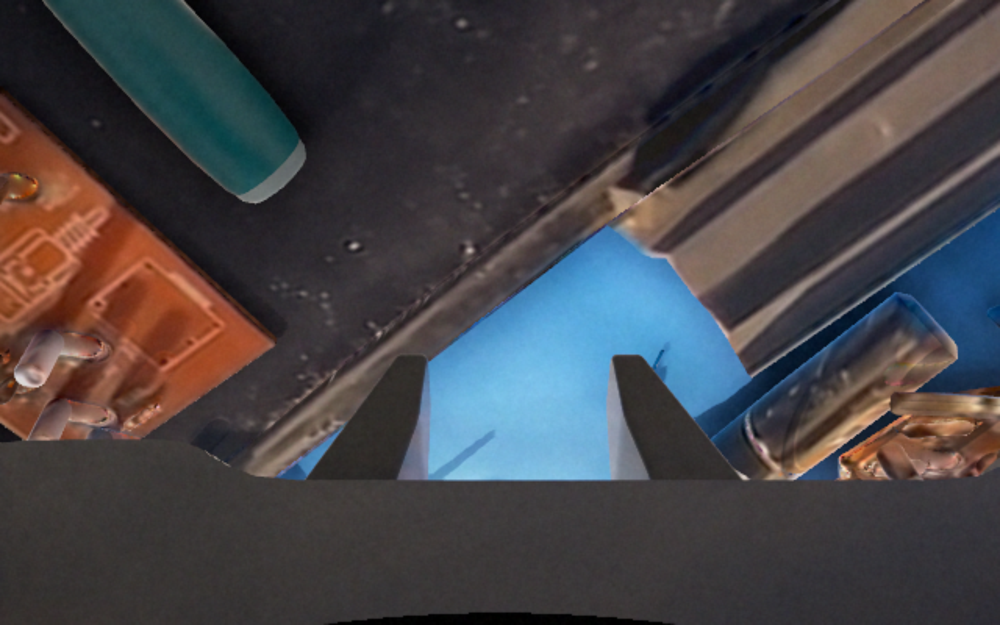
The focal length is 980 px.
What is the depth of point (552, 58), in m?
0.160
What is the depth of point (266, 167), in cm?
15.2
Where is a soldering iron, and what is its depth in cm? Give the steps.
Pixel: (871, 377)
Endpoints: (808, 361), (862, 429)
Apparent span = √((862 − 808)² + (429 − 361)²) = 87 px
True span ≈ 1.7 cm
Distance from the camera = focal length × true span ÷ apparent span = 980 × 1.7 ÷ 87 = 19.1 cm
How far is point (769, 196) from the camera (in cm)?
17.6
